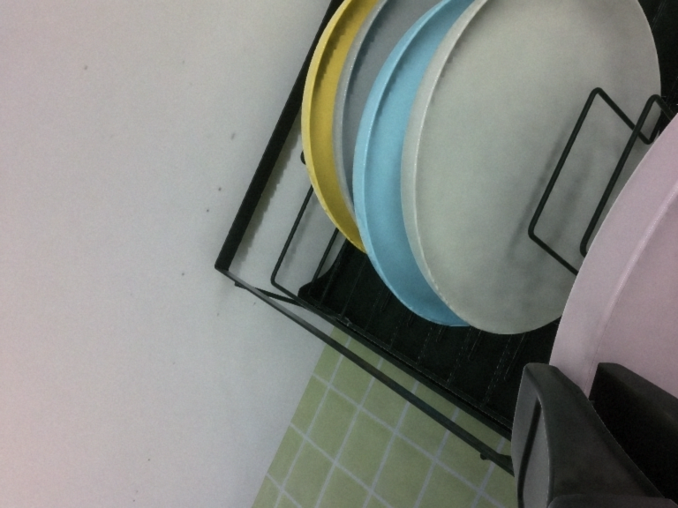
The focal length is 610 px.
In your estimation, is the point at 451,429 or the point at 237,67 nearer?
the point at 451,429

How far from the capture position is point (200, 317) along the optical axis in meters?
0.486

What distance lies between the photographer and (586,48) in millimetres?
321

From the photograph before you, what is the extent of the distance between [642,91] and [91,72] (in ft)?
1.085

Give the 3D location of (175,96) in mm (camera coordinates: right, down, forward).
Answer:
(-114, -109, 421)

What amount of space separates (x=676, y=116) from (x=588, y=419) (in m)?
0.055

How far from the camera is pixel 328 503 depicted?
468 millimetres

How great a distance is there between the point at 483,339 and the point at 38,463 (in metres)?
0.327

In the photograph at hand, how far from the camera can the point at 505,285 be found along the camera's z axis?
0.335 meters

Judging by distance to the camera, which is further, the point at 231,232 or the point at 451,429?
the point at 231,232

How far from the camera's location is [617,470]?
0.078m

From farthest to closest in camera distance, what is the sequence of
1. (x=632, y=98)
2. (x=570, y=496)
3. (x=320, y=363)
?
(x=320, y=363) > (x=632, y=98) > (x=570, y=496)

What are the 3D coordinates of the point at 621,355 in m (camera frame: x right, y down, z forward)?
(0.061, 0.022, 0.131)

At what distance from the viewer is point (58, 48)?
0.367 meters

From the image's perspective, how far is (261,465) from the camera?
577mm

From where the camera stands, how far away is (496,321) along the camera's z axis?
323mm

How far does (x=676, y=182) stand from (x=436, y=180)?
0.192m
